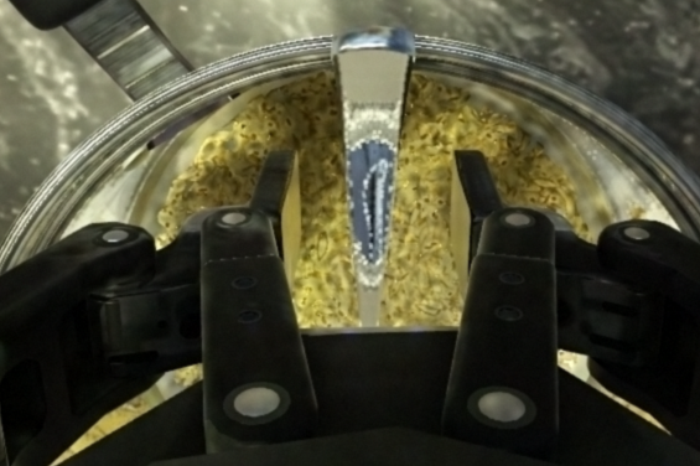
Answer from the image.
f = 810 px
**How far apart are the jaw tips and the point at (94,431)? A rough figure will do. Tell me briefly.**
Close to 0.11 m.

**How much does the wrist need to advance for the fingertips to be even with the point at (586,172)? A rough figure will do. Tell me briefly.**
Close to 0.06 m.

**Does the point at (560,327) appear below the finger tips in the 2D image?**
Yes.

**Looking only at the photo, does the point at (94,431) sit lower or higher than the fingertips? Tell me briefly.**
In the photo, the point at (94,431) appears lower than the fingertips.

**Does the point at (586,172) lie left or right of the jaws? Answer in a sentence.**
The answer is right.

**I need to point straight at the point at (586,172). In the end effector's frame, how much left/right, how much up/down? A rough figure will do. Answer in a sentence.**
Move 0.06 m to the right and 0.02 m down.

